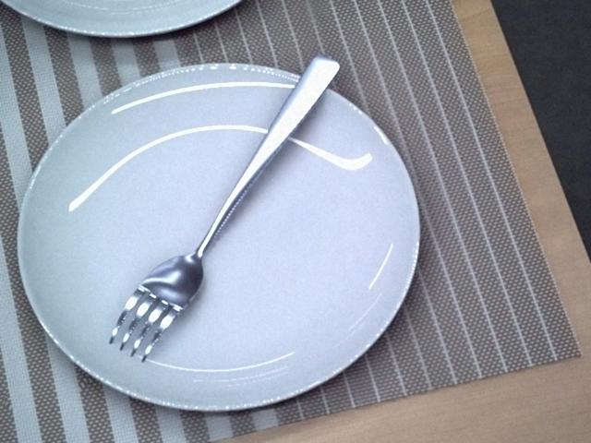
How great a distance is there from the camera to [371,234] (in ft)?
3.103

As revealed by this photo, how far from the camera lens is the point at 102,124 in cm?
97.7

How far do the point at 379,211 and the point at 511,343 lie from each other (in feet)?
0.312

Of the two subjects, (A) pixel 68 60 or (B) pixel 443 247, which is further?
(A) pixel 68 60

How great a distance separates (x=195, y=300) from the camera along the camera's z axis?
0.931 metres

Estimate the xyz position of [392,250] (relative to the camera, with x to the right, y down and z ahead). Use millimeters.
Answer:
(49, 14, 936)

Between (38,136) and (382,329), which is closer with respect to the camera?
(382,329)

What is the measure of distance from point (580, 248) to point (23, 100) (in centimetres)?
30.4

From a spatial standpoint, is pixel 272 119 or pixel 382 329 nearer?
pixel 382 329

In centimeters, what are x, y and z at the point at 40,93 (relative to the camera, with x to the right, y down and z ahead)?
(-13.6, -6.8, 100.3)

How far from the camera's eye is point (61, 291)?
930 millimetres

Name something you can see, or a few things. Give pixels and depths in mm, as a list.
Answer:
- metal utensil [184, 272]: 931 mm

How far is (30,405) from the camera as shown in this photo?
2.985 feet

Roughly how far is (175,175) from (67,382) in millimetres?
125

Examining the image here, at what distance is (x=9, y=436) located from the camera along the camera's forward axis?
0.902 m

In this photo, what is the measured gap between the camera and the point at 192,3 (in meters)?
1.021

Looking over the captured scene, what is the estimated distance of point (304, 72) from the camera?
981 millimetres

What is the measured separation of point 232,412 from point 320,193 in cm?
12.8
